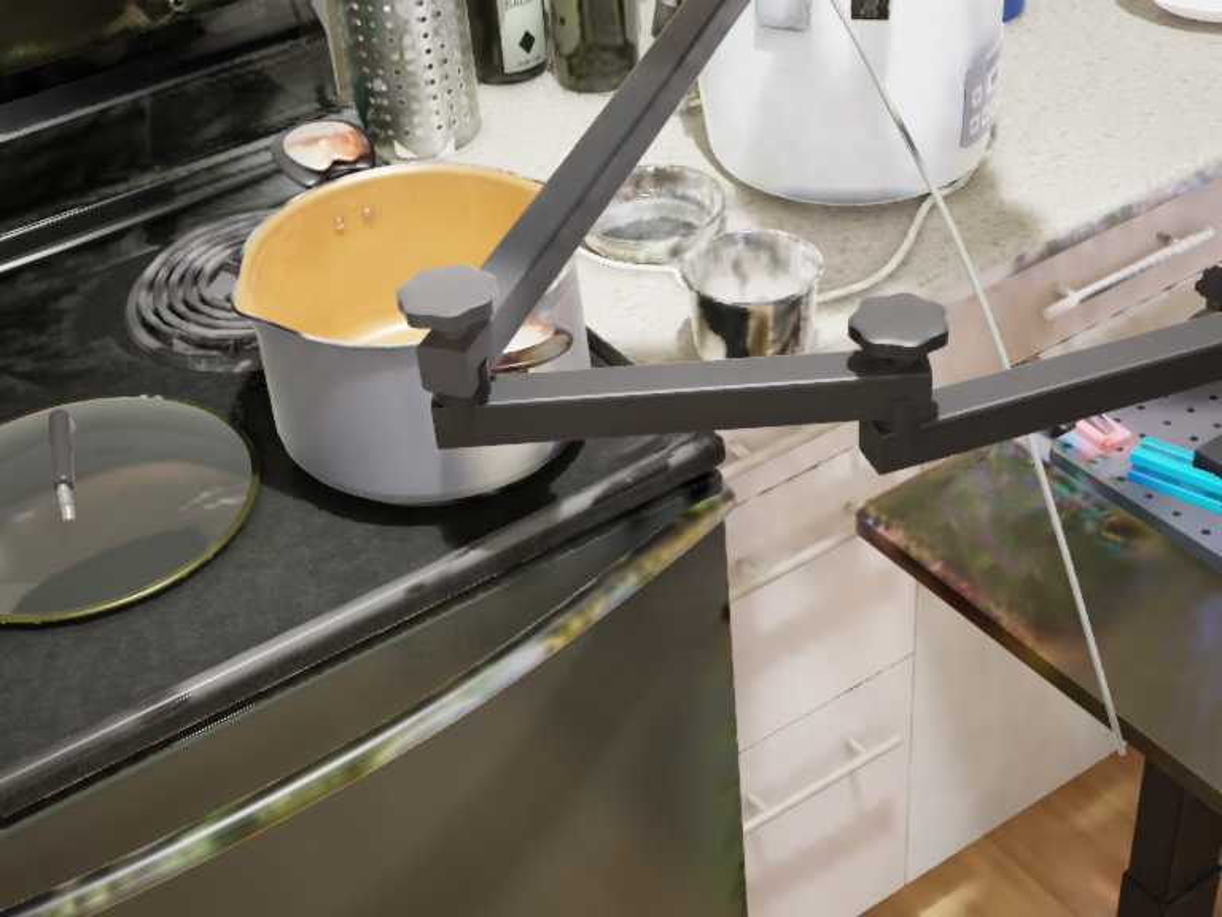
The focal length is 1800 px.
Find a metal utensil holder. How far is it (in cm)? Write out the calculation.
Pixel: (463, 128)
Endpoints: (348, 83), (473, 67)
Size in the image = √((473 − 348)² + (83 − 67)²) = 126 px
Actual size ≈ 11.6 cm
Depth = focal length × actual size / size in the image = 1800 × 11.6 / 126 = 165.7 cm
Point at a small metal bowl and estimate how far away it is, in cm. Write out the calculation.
Pixel: (766, 273)
Endpoints: (689, 297), (815, 288)
Size in the image = √((815 − 689)² + (297 − 288)²) = 126 px
Actual size ≈ 9.3 cm
Depth = focal length × actual size / size in the image = 1800 × 9.3 / 126 = 132.9 cm
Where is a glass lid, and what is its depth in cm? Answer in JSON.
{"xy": [129, 460], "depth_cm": 123.0}
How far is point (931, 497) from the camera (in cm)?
132.2
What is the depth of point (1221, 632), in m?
1.19
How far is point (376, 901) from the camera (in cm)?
128.3
